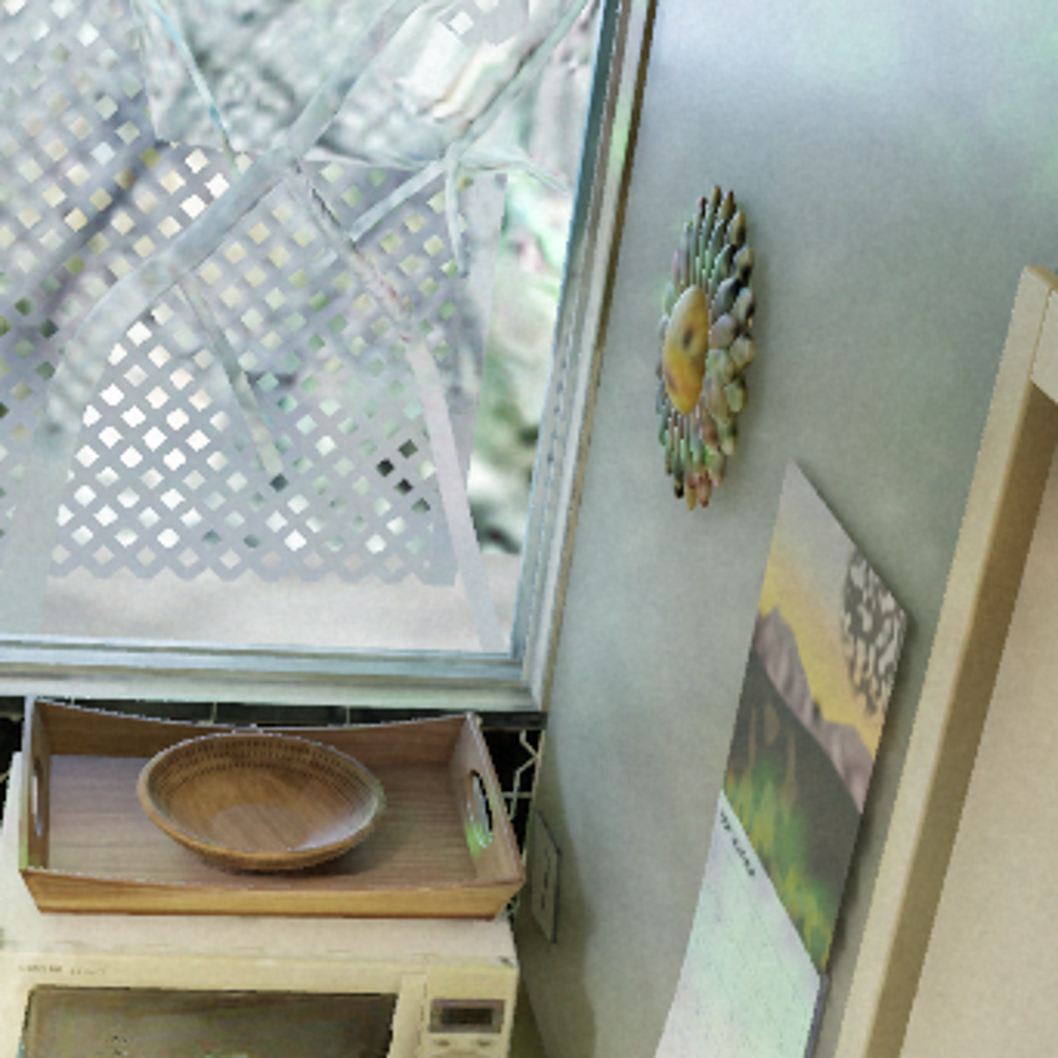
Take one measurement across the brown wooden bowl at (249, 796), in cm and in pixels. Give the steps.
Physical span ≈ 25.2 cm
Edges: (139, 801), (382, 801)
Span in pixels = 382 - 139 = 243 px
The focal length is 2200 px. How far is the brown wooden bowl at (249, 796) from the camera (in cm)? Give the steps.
Distance from the camera = focal length × physical span / span in pixels = 2200 × 25.2 / 243 = 228.1 cm
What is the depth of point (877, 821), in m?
1.601
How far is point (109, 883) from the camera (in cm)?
213.3
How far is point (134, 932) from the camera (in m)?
2.151
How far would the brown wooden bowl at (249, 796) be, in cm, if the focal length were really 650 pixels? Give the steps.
Distance from the camera = focal length × physical span / span in pixels = 650 × 25.2 / 243 = 67.4 cm
